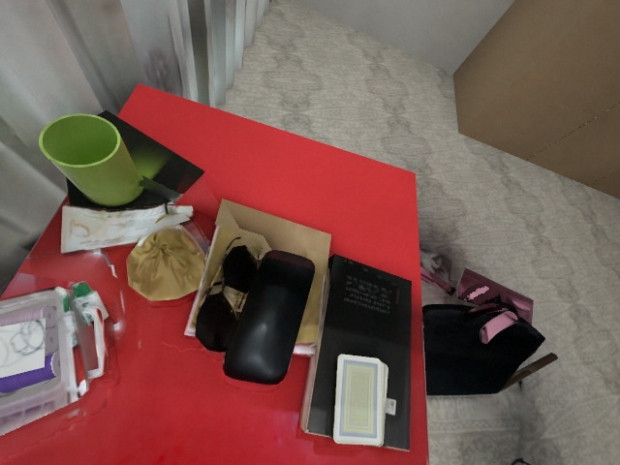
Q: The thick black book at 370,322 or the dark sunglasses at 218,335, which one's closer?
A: the dark sunglasses
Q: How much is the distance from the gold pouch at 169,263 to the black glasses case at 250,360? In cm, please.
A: 15.0 cm
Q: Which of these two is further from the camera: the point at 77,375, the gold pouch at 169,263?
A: the gold pouch at 169,263
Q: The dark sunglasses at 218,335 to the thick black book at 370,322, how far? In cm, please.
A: 20.1 cm
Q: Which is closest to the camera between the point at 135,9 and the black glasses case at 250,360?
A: the black glasses case at 250,360
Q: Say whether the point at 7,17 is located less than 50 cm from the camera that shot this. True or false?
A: true
